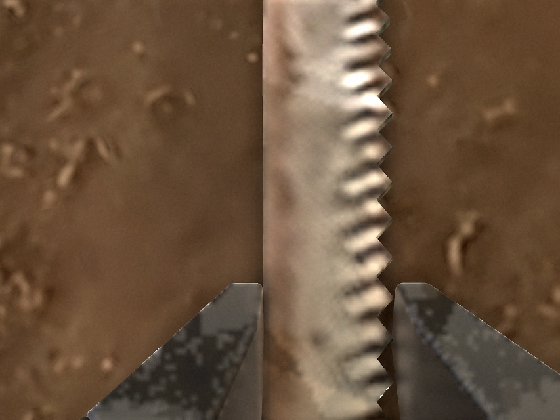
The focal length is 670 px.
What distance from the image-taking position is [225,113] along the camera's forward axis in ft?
0.428

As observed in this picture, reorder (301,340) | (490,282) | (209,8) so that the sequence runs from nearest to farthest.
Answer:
(301,340), (490,282), (209,8)

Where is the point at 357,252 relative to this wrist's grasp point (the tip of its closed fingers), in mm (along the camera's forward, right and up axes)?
(2, 6, 9)

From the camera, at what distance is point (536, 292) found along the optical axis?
0.113 meters

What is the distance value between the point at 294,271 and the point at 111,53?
2.79 inches

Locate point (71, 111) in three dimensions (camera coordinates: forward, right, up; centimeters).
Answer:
(13.5, -4.2, 2.0)

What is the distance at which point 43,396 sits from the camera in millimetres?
119

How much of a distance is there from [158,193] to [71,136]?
0.87 inches

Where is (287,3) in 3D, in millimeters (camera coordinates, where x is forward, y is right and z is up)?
(106, 1, 33)

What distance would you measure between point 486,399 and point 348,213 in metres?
0.041

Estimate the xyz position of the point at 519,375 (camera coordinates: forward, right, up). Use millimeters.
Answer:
(61, 22, -15)

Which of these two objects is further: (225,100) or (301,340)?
(225,100)

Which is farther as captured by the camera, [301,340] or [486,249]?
[486,249]

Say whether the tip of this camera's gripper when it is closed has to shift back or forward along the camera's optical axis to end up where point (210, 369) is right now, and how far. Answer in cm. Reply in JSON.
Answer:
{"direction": "back", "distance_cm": 2.7}

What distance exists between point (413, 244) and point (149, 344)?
50mm

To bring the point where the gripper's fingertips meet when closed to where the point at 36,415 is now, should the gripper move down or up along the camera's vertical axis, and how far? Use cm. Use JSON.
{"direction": "down", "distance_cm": 2.1}

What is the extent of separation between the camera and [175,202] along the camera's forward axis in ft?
0.415

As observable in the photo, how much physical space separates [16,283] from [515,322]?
0.090 m

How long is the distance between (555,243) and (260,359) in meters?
0.062

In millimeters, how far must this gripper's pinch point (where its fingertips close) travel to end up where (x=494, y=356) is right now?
30

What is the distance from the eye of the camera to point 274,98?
10.1 centimetres

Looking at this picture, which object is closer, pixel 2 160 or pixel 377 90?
pixel 377 90

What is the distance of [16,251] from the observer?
0.128 m

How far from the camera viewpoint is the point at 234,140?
0.129m

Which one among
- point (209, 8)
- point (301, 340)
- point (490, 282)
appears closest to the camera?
point (301, 340)

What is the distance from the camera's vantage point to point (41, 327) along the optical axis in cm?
12.3

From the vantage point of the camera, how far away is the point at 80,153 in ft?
0.432
